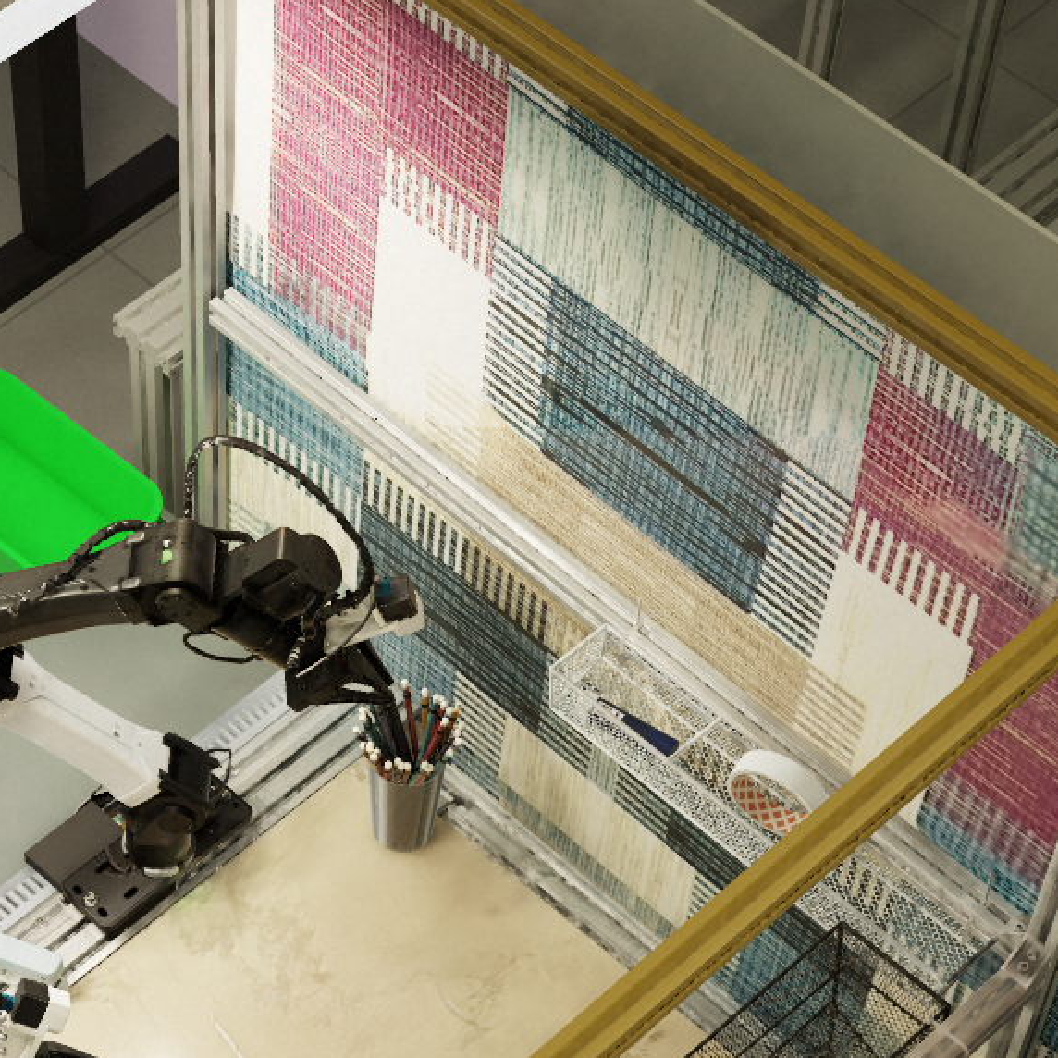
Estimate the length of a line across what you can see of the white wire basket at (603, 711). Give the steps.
True size ≈ 8.9 cm
Opposite edges: (642, 780), (705, 701)
Size in the image = sqrt((705 - 642)^2 + (780 - 701)^2) = 101 px
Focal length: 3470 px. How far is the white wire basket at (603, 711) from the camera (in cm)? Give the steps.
Depth = focal length * true size / size in the image = 3470 * 8.9 / 101 = 305.8 cm
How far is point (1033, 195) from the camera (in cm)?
392.0
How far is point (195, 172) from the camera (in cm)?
314.5
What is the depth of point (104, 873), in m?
3.379
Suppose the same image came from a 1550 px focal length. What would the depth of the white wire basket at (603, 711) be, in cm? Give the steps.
Depth = focal length * true size / size in the image = 1550 * 8.9 / 101 = 136.6 cm
